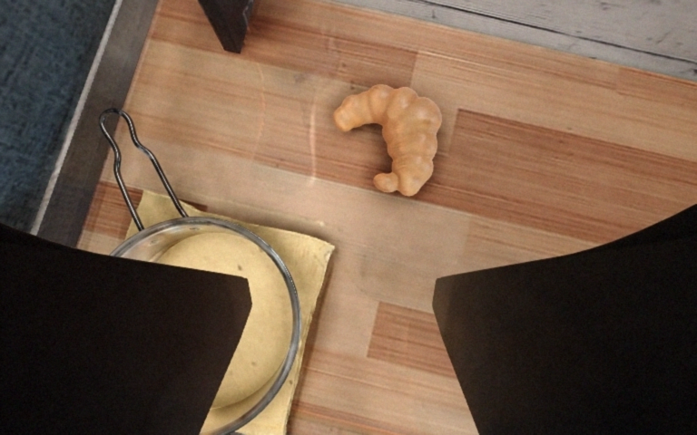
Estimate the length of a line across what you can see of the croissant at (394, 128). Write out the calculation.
Actual span: about 5.7 cm
Endpoints: (368, 89), (428, 178)
Span in the image = sqrt((428 - 368)^2 + (178 - 89)^2) = 107 px
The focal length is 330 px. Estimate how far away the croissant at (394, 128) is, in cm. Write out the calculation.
Distance from the camera = focal length * actual span / span in the image = 330 * 5.7 / 107 = 17.6 cm
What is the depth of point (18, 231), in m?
0.035
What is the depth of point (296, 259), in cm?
17.3
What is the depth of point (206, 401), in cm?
7.6
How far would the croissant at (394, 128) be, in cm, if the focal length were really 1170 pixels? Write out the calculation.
Distance from the camera = focal length * actual span / span in the image = 1170 * 5.7 / 107 = 62.3 cm
